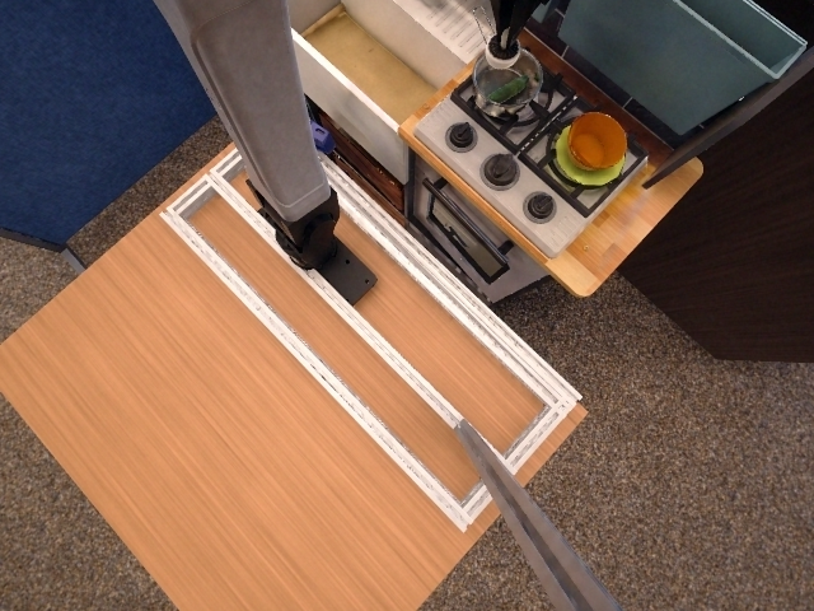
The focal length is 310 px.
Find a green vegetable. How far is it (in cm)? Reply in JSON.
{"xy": [500, 96], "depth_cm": 43.5}
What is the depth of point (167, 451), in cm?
42.2
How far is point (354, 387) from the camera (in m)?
0.43
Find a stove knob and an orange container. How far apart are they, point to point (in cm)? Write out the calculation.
Stove knob: at (495, 173), depth: about 44.0 cm
Orange container: at (607, 135), depth: about 43.0 cm
Difference in the image plane: about 16.0 cm
Depth difference = 44.0 - 43.0 = 1.0 cm
Straight-line distance = sqrt(difference in the image plane^2 + depth difference^2) = sqrt(16.0^2 + 1.0^2) = 16.0 cm
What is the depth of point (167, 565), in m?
0.40
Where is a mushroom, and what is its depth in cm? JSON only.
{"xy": [497, 57], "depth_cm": 39.9}
